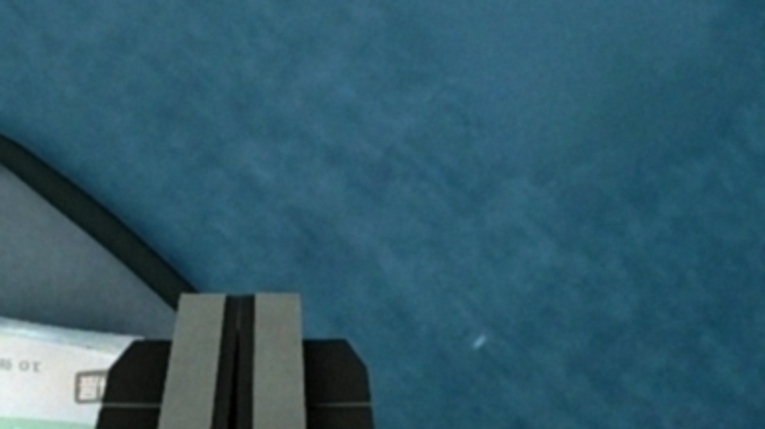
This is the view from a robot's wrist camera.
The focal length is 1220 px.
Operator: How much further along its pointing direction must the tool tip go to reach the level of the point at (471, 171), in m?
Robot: About 0.169 m.
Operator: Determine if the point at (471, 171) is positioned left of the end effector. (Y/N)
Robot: N.
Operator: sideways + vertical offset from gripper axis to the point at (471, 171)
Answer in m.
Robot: Right 0.053 m and down 0.068 m.
